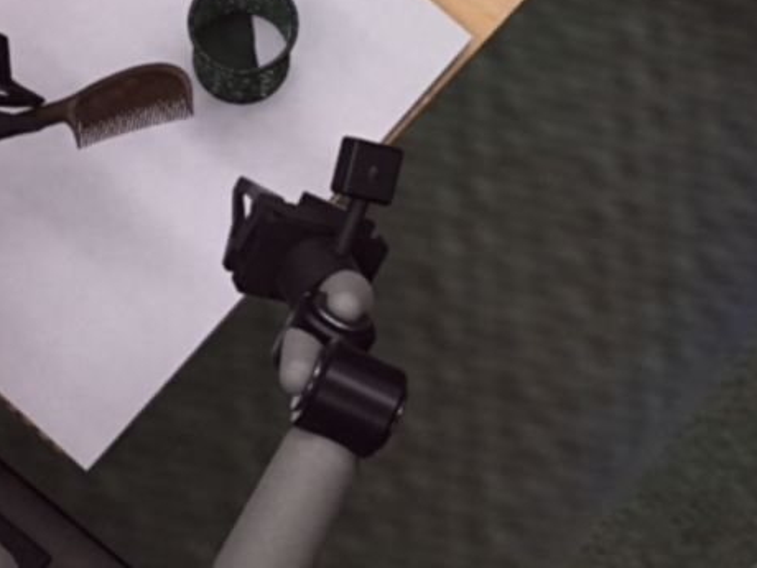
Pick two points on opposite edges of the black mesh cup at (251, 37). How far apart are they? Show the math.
True size ≈ 8.6 cm
Edges: (189, 37), (295, 37)
Size in the image = 295 - 189 = 106 px
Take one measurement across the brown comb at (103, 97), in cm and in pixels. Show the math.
True size ≈ 4.3 cm
Edges: (98, 79), (113, 131)
Size in the image = sqrt((113 - 98)^2 + (131 - 79)^2) = 54 px
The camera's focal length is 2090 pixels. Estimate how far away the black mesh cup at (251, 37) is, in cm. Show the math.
Depth = focal length * true size / size in the image = 2090 * 8.6 / 106 = 169.6 cm
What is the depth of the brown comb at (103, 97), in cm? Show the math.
Depth = focal length * true size / size in the image = 2090 * 4.3 / 54 = 166.4 cm
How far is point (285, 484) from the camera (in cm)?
135.6
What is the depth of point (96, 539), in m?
2.212
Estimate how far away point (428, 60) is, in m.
1.808
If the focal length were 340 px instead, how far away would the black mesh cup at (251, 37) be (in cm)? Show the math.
Depth = focal length * true size / size in the image = 340 * 8.6 / 106 = 27.6 cm
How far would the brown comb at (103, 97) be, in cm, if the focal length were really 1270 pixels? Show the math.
Depth = focal length * true size / size in the image = 1270 * 4.3 / 54 = 101.1 cm
